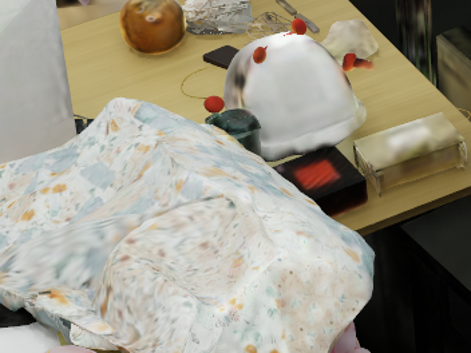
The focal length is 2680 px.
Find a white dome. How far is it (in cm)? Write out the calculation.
Pixel: (304, 106)
Opposite edges: (243, 47), (347, 137)
Apparent span = sqrt((347 - 243)^2 + (137 - 47)^2) = 138 px
True span ≈ 22.4 cm
Distance = focal length * true span / apparent span = 2680 * 22.4 / 138 = 435.0 cm
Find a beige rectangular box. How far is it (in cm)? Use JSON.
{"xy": [430, 145], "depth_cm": 429.9}
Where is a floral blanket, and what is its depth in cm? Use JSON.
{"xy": [233, 266], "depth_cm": 346.9}
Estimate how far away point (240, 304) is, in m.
3.422
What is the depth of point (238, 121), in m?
4.243
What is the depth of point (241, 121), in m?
4.242
